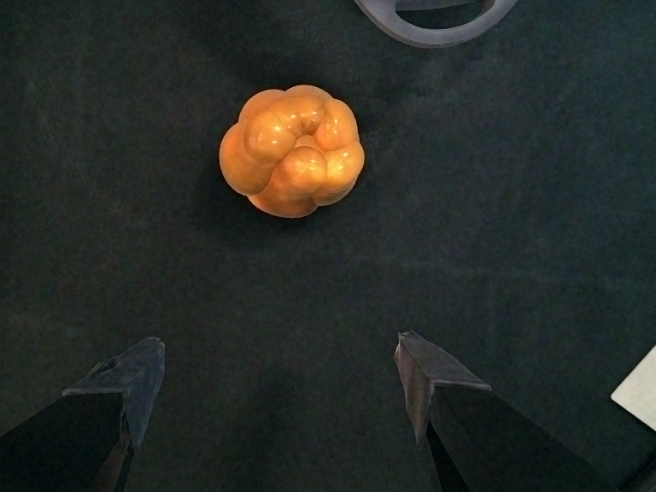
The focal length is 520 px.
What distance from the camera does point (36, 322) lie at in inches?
8.53

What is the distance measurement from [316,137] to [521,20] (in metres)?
0.11

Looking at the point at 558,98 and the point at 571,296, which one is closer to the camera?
the point at 558,98

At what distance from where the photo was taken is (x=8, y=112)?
195mm

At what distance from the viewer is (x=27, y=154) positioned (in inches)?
7.87

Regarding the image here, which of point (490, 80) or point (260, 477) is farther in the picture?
point (260, 477)

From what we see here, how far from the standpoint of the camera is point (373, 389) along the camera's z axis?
0.774ft

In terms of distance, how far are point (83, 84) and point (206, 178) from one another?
59mm

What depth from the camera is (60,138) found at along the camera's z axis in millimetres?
199

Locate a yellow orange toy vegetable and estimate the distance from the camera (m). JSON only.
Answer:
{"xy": [283, 136], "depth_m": 0.149}

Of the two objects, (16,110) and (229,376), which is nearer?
(16,110)

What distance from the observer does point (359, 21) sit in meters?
0.20

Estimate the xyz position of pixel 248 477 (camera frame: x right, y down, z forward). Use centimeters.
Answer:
(-3.8, 10.8, 24.2)

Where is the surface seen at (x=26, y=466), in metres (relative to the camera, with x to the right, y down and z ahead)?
(-0.054, 0.040, 0.090)

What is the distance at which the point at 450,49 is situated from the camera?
0.667ft

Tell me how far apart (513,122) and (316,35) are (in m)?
0.09

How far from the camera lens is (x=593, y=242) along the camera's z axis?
0.23 metres

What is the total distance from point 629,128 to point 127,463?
216 mm
